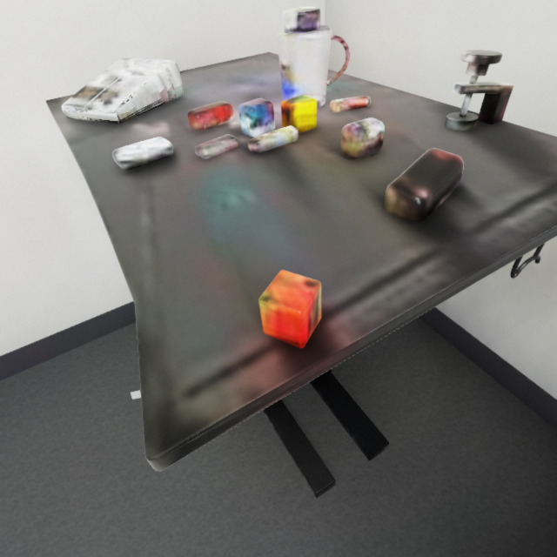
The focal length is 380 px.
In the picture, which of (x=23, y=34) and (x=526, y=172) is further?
(x=23, y=34)

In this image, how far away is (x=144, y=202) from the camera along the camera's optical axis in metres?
0.51

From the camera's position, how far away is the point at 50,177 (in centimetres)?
102.9

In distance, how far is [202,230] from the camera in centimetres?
44.9

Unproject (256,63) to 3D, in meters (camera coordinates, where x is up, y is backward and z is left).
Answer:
(0.593, -1.043, 0.061)

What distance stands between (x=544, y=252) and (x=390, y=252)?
0.68 metres

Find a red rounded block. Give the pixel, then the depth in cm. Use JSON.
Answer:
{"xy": [222, 111], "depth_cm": 69.0}

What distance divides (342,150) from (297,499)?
83.8cm

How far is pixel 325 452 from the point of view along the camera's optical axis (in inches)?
40.26

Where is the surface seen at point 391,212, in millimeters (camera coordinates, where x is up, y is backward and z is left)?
(77, -443, -132)

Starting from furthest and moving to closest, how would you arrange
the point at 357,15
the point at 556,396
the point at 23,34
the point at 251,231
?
the point at 357,15, the point at 556,396, the point at 23,34, the point at 251,231

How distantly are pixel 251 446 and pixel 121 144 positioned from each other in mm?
829

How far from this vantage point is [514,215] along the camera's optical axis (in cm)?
42.3

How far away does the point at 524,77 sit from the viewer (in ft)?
2.47

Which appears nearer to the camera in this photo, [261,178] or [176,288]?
[176,288]

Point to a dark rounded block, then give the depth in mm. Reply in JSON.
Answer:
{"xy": [426, 187], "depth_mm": 422}

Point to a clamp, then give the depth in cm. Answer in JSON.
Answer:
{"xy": [497, 110], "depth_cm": 59.8}

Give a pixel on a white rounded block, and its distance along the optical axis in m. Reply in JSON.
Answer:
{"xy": [150, 146], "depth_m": 0.589}

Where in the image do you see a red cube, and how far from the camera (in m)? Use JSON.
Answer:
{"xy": [301, 314], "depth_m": 0.280}

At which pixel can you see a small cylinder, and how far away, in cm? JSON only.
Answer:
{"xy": [361, 103], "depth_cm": 70.5}

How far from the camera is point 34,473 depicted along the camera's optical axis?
104.4 cm

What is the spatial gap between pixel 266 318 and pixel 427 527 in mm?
867

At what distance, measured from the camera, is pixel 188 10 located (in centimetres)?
97.9
